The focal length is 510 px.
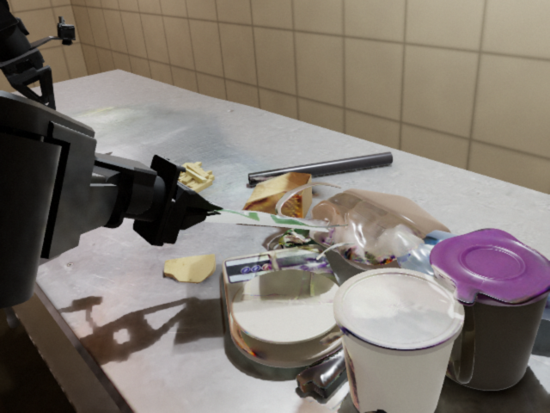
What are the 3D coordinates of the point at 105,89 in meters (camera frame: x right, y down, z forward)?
(-0.617, -0.426, 1.872)

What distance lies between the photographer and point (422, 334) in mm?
453

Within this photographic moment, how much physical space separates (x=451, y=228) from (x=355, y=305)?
1.321 feet

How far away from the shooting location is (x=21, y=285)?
10.45 inches

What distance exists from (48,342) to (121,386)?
1245mm

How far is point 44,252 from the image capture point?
12.82 inches

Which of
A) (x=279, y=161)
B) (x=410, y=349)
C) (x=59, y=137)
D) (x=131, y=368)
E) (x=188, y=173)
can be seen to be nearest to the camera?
(x=59, y=137)

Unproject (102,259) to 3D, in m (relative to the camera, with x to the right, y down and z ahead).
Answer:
(-0.276, 0.085, 0.826)

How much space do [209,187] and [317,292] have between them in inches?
18.02

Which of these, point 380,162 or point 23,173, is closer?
point 23,173

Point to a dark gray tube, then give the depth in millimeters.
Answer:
[326, 167], 1039 millimeters

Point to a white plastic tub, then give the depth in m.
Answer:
(388, 313), 0.481 m

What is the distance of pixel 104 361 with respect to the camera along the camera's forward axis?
618 mm

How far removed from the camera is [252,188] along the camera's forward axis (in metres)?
1.02

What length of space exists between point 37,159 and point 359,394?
1.253 ft

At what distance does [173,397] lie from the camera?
564 millimetres

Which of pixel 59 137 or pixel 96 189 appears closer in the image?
pixel 59 137

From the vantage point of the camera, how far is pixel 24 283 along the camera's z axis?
0.27m

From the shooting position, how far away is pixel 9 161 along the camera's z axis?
9.57 inches
